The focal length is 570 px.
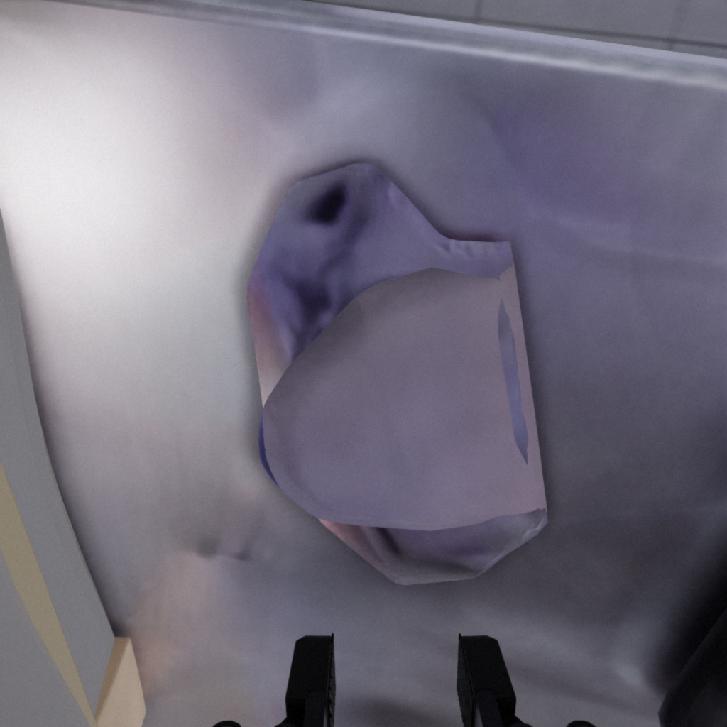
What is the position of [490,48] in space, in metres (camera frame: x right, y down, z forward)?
(0.031, -0.076, 0.138)

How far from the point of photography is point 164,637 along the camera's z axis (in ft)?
0.939

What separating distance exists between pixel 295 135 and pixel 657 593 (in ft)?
0.821

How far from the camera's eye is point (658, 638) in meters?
0.281

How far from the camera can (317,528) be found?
0.779ft

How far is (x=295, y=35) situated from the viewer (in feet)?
0.447

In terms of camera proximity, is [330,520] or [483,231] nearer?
[483,231]

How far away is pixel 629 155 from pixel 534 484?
117mm

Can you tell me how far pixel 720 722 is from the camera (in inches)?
11.63

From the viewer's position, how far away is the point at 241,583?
260mm

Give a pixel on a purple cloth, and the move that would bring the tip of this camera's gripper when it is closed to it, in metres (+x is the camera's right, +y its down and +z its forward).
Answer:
(445, 450), offset (0.020, -0.041, 0.057)

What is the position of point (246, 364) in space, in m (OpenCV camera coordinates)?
(-0.039, 0.000, 0.191)

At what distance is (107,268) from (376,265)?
0.266 feet

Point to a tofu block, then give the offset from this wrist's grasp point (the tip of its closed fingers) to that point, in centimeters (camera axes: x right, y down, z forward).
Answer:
(128, 703), offset (-12.4, 9.8, 14.6)

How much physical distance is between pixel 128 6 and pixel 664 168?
0.141 metres

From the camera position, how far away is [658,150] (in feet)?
0.493

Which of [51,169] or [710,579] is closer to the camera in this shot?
[51,169]

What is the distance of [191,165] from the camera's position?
0.505 feet

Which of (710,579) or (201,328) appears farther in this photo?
(710,579)
